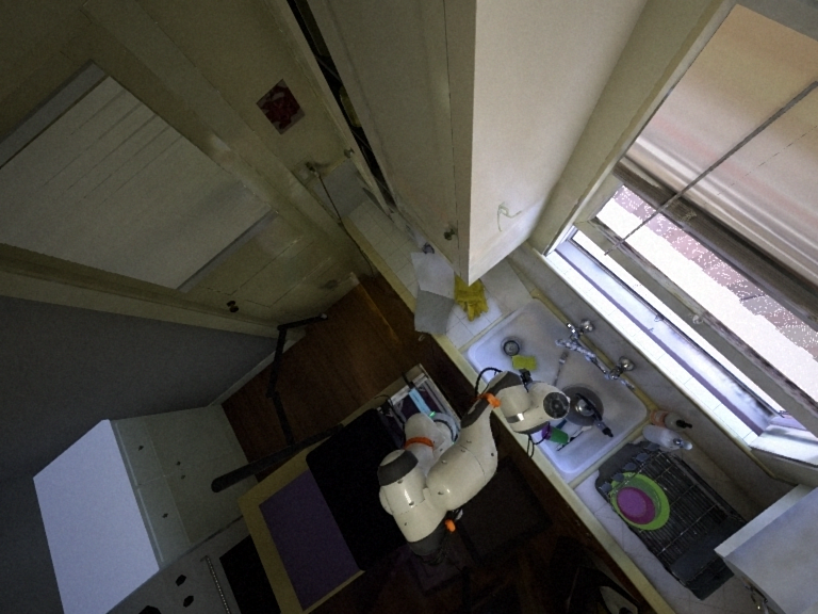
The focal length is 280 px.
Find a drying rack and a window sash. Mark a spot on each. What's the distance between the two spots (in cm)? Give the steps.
Drying rack: pixel (698, 566), depth ≈ 96.8 cm
Window sash: pixel (729, 349), depth ≈ 77.5 cm
Gap in the image plane ≈ 78.8 cm
Depth gap = 96.8 − 77.5 = 19.3 cm
Distance = √(gap in the image plane² + depth gap²) = √(78.8² + 19.3²) = 81.1 cm
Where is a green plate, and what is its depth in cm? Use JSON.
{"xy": [654, 491], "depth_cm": 108.7}
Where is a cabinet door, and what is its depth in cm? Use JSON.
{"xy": [373, 35], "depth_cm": 45.3}
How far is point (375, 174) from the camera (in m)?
1.311
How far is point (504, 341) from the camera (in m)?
1.571
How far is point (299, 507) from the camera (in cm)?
139.4
